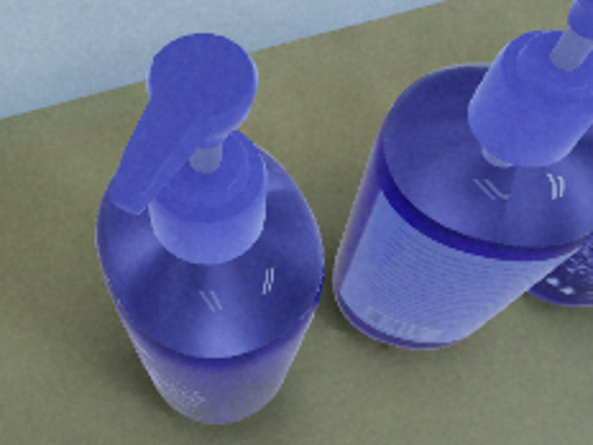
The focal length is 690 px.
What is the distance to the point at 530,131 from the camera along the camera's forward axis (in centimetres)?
18.9

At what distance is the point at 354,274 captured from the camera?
0.926 feet

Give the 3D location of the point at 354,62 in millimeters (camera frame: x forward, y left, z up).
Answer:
(394, -28, 88)

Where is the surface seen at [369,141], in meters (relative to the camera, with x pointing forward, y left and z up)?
(0.372, -0.035, 0.042)

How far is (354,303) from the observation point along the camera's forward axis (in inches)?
11.79

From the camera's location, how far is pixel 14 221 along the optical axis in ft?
1.090

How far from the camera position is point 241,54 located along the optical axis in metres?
0.136

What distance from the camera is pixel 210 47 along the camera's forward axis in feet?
0.445

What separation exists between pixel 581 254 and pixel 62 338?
225mm

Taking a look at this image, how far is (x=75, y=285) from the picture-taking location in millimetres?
321

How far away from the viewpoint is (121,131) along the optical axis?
0.360m

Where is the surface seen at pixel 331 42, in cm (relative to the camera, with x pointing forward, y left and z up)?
(39.8, -1.6, 10.1)

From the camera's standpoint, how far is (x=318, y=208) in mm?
352

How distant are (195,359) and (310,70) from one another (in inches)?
9.34
